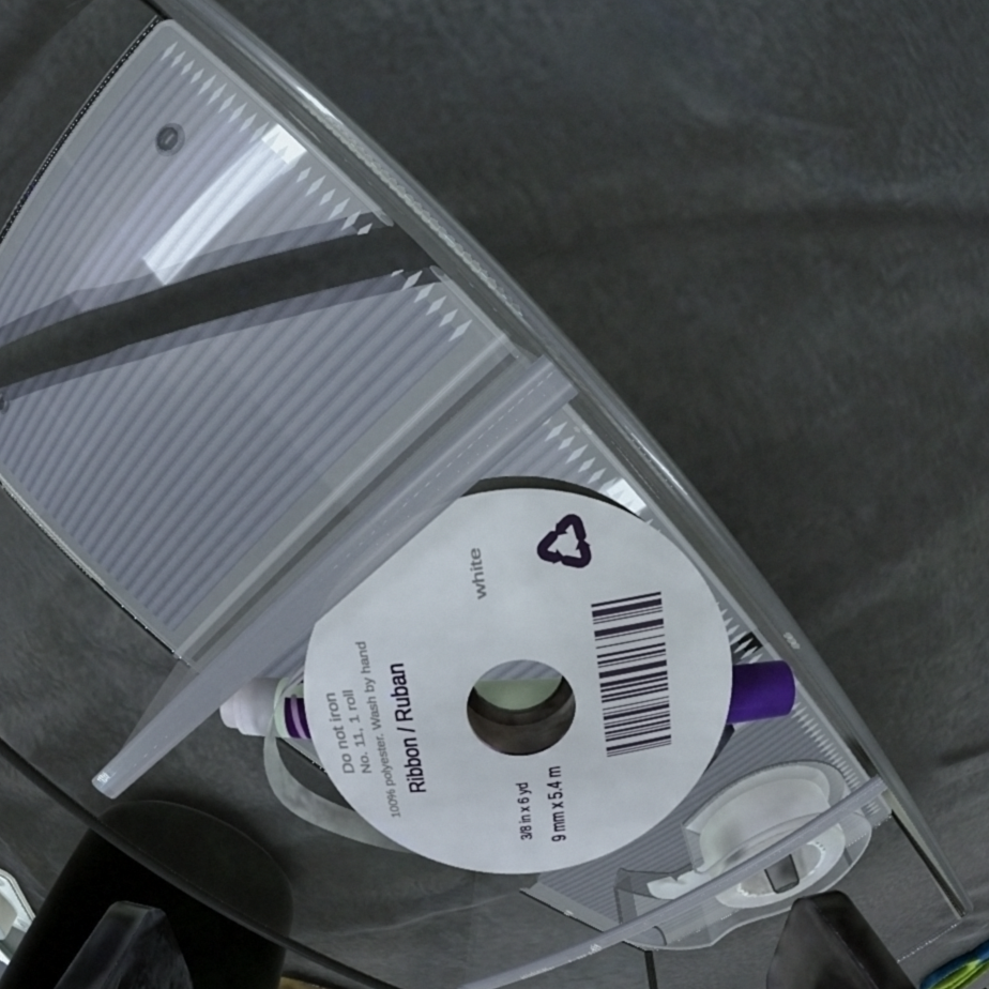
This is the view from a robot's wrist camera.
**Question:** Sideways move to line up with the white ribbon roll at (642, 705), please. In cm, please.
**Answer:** Right 3.1 centimeters.

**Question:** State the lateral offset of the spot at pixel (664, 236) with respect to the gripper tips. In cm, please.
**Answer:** Right 3.5 centimeters.

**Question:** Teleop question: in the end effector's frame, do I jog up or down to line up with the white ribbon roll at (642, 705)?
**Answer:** Up.

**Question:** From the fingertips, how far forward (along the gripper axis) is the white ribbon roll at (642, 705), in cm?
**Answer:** 3.4 centimeters.

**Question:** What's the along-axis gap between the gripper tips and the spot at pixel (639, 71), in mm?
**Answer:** 36 millimeters.

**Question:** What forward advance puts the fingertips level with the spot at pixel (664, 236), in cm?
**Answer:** 4.2 centimeters.

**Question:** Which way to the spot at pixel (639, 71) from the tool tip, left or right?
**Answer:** Right.

